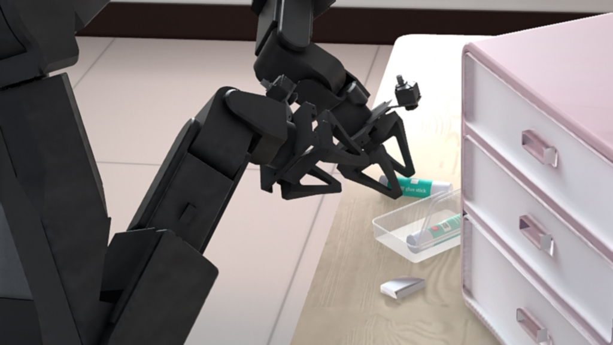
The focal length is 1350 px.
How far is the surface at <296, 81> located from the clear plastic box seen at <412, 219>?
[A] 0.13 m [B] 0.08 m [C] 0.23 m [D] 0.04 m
[C] 0.23 m
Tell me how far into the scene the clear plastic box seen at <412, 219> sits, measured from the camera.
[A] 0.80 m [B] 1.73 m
[B] 1.73 m
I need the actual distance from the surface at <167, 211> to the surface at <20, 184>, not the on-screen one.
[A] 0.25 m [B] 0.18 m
[B] 0.18 m
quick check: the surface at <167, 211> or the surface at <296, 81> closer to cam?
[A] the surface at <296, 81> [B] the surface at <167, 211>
[B] the surface at <167, 211>
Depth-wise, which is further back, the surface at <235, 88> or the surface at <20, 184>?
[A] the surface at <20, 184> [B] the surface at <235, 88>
[B] the surface at <235, 88>
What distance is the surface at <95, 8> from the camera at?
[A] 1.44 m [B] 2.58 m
[A] 1.44 m
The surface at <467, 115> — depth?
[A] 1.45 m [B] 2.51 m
[A] 1.45 m
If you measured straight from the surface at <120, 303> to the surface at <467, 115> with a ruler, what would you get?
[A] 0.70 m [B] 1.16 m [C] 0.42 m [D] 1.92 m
[C] 0.42 m
